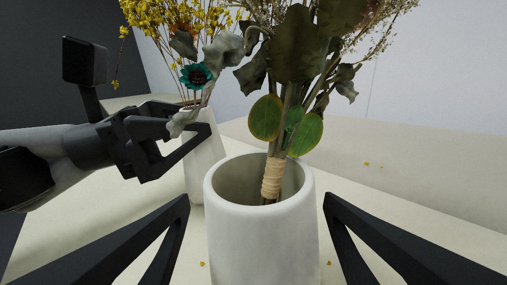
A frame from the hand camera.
<question>Check: the yellow flower bouquet at (144, 20) lies to the left of the end effector?</question>
<answer>yes</answer>
<question>Check: point (489, 205) lies to the left of the end effector?</question>
<answer>no</answer>
<question>Check: point (64, 47) lies to the left of the end effector?</question>
<answer>yes</answer>
<question>Check: point (454, 236) lies to the left of the end effector?</question>
<answer>no</answer>
<question>If I'm looking through this camera, how far away is the yellow flower bouquet at (144, 20)? Round it.</question>
<answer>0.15 meters</answer>
<question>Point (489, 205): does the gripper go up or down in its camera picture to point straight at it?</question>
<answer>down</answer>
<question>how far forward must the claw go to be level with point (489, 205)
Round it.</question>
<answer>0.08 meters</answer>
